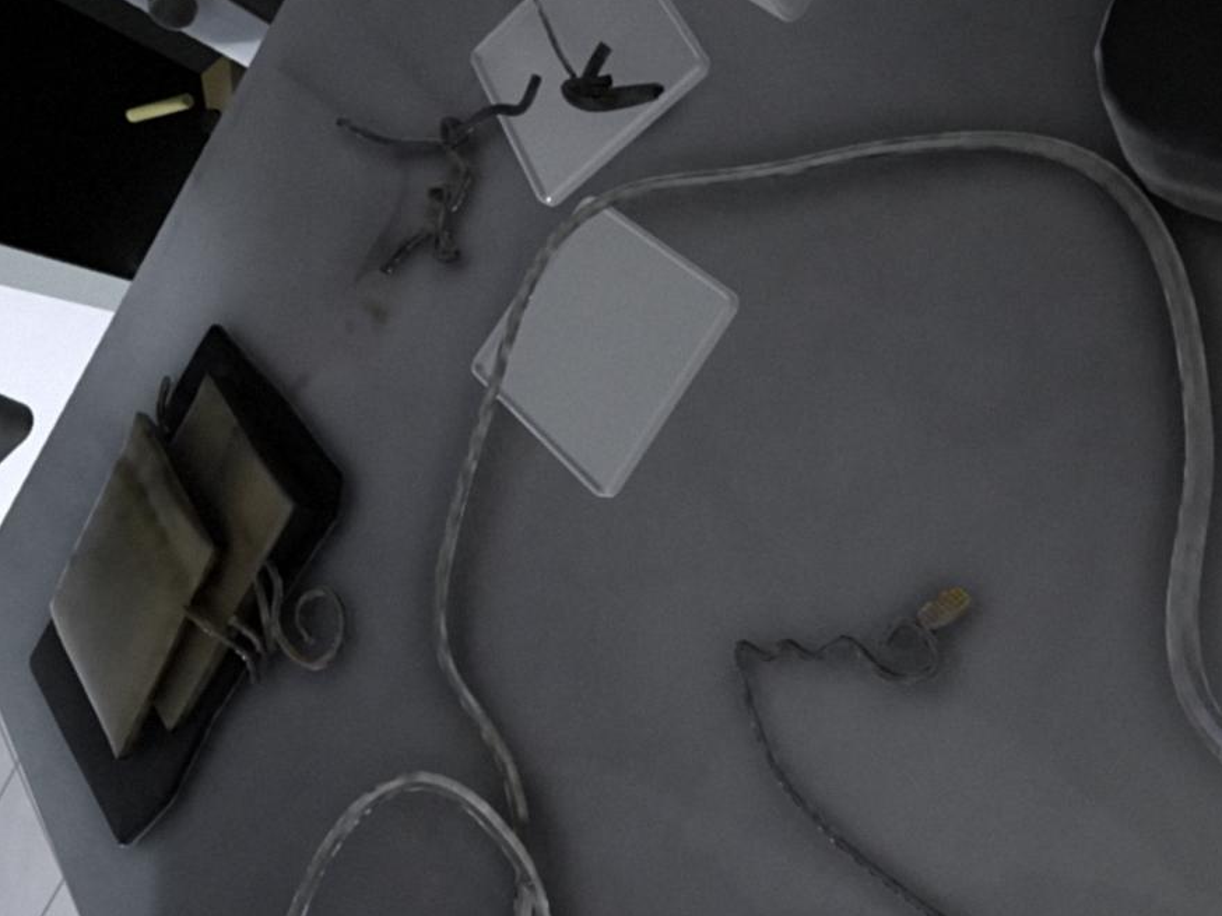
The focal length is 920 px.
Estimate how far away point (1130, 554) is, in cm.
15.3
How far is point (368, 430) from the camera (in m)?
0.26
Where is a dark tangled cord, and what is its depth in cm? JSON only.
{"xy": [442, 230], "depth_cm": 25.2}
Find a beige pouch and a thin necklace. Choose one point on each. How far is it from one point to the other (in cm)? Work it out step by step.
Beige pouch: pixel (227, 445), depth ≈ 27.1 cm
Thin necklace: pixel (856, 855), depth ≈ 16.7 cm
Offset in the image plane ≈ 16.5 cm
Depth offset = 27.1 − 16.7 = 10.4 cm
Straight-line distance = √(offset in the image plane² + depth offset²) = √(16.5² + 10.4²) = 19.5 cm
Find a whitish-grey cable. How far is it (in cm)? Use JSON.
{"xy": [1183, 611], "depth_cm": 12.1}
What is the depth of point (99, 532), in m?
0.30
